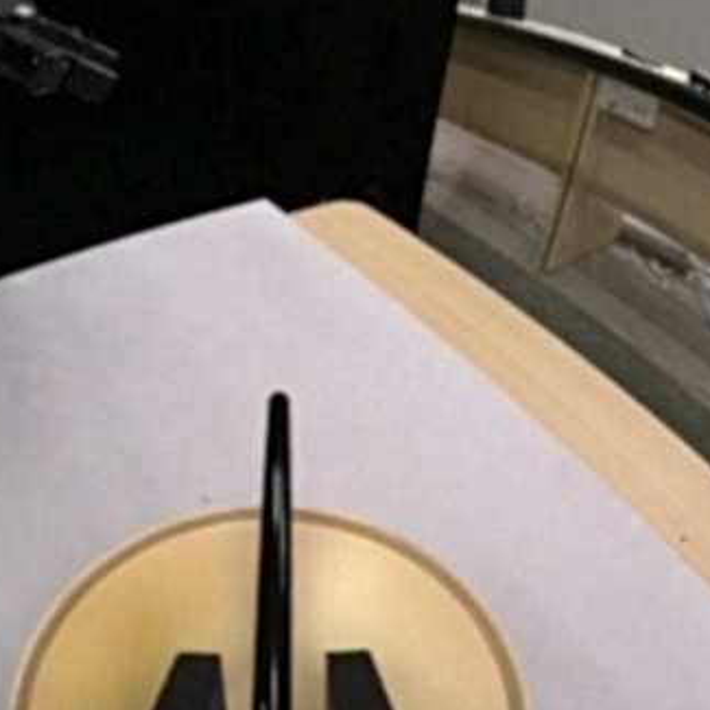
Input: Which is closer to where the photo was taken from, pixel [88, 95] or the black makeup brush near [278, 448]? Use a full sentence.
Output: Of pixel [88, 95] and the black makeup brush near [278, 448], the camera is closer to the black makeup brush near [278, 448].
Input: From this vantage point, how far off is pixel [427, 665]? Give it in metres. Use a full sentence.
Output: From the lens, pixel [427, 665] is about 0.080 m away.
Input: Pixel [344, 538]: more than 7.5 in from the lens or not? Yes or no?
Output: no
